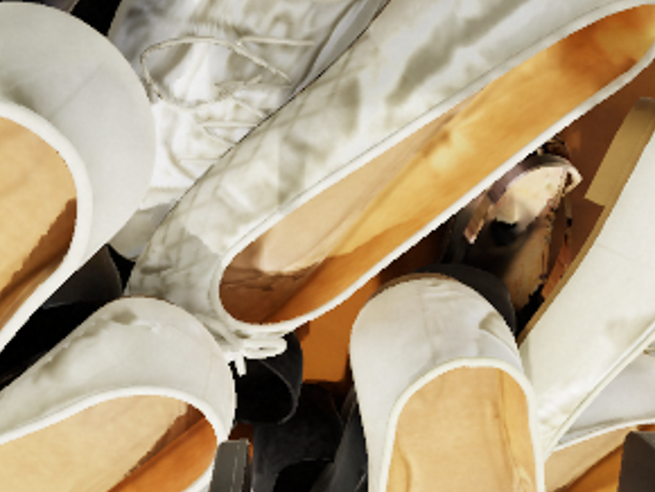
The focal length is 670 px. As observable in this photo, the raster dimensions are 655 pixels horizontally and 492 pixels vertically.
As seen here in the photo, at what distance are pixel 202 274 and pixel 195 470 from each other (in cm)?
7.2

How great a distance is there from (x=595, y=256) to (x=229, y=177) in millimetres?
171

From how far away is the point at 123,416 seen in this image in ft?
0.82

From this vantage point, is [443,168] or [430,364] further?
[443,168]

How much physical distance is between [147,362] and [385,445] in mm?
99

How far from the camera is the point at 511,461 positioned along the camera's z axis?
1.059 feet

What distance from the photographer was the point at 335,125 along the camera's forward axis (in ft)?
0.76

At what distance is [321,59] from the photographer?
25.8 cm

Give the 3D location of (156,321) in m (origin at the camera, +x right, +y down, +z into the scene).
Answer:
(-0.058, 0.026, 0.222)

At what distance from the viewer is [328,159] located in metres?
0.23

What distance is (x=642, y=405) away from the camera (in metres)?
0.38

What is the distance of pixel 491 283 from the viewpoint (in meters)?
0.34

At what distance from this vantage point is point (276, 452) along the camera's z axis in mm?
405

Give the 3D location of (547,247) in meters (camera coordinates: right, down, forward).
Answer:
(0.124, 0.003, 0.397)

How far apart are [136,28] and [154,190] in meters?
0.06

